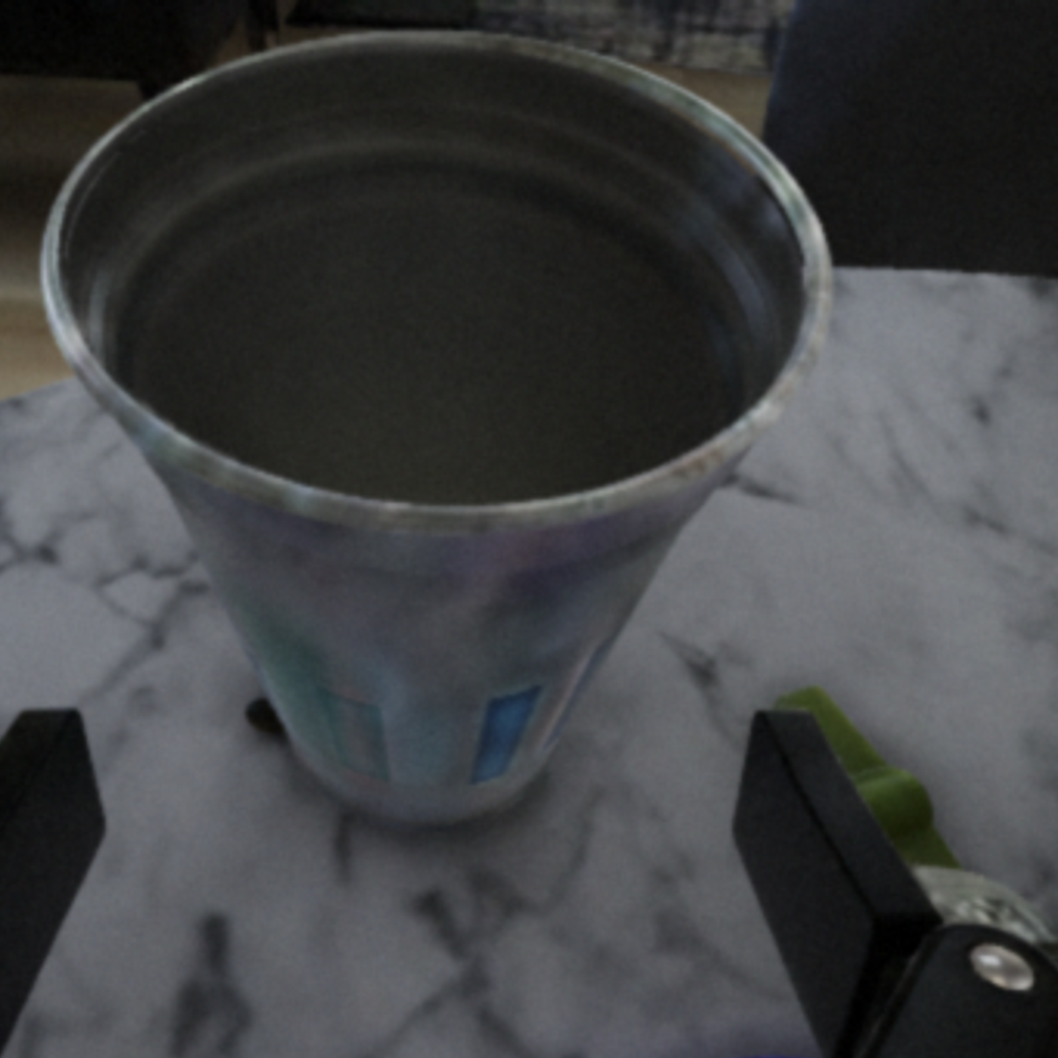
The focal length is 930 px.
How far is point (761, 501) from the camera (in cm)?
25.4
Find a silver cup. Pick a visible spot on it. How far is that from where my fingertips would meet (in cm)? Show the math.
Where the fingertips would meet: pixel (418, 712), depth ≈ 13.6 cm
Silver cup: pixel (435, 587), depth ≈ 10.6 cm
Forward = object depth - fingertip depth = 10.6 - 13.6 = -3.0 cm
Right of the fingertips ≈ 0.3 cm
Down from the fingertips ≈ -1.7 cm
Total distance = √(forward² + right² + down²) = √((-3.0)² + 0.3² + (-1.7)²) = 3.5 cm
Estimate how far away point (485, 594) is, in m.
0.107
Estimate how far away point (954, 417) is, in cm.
27.0
